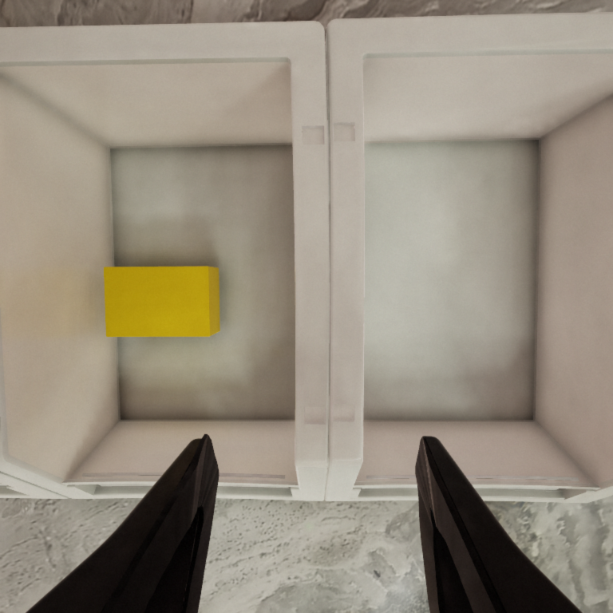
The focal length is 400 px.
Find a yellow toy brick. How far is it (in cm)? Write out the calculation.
Location: (194, 306)
Endpoints: (104, 302), (219, 301)
Size in the image = sqrt((219 - 104)^2 + (302 - 301)^2) = 115 px
True size ≈ 5.1 cm
Distance = focal length * true size / size in the image = 400 * 5.1 / 115 = 17.7 cm
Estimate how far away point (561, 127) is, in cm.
18.0
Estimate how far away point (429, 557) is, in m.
0.089
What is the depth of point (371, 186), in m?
0.200
